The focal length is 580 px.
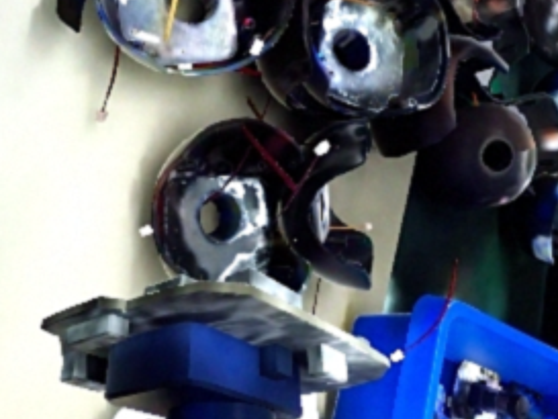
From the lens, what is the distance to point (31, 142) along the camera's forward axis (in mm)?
231

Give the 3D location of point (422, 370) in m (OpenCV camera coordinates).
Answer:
(0.067, 0.076, 0.286)

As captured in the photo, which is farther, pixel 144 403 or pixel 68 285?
pixel 68 285

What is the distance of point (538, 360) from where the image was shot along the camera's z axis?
36.9cm

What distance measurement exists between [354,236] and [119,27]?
0.166 metres

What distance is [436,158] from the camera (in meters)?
0.402

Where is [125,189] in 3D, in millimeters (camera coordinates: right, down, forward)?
(-70, -9, 258)

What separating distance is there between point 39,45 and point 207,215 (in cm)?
11.0

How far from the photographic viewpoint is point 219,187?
267 mm

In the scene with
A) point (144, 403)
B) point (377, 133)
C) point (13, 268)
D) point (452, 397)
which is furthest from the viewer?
point (452, 397)

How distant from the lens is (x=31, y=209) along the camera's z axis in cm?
23.1

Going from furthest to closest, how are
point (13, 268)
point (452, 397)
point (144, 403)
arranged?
point (452, 397), point (13, 268), point (144, 403)

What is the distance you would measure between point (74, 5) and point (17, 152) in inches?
2.50

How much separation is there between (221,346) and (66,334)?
0.83 inches

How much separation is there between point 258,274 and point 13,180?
0.614ft

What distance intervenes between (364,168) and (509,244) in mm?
210

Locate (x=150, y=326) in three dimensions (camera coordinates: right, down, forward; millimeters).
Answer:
(-17, 15, 76)

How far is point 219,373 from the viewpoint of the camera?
75 millimetres

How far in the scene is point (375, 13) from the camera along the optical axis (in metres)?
0.307

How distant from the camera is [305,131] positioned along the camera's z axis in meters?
0.330

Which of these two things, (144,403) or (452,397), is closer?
(144,403)

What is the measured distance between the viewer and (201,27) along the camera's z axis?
0.254 m

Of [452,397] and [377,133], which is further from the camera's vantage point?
[452,397]
